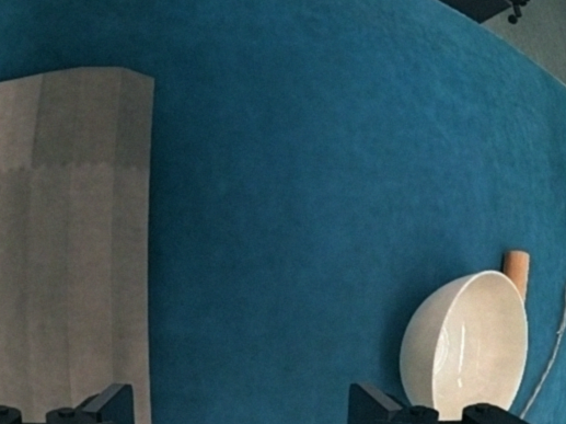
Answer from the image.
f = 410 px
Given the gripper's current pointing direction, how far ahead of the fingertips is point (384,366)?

About 125 mm.

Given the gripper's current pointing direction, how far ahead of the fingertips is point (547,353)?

About 225 mm.

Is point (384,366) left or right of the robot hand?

I'd say right.

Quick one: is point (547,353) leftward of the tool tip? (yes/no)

No.

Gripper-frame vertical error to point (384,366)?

The gripper should go 16 mm down.

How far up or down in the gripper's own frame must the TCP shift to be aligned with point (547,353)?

You'd move 52 mm down.

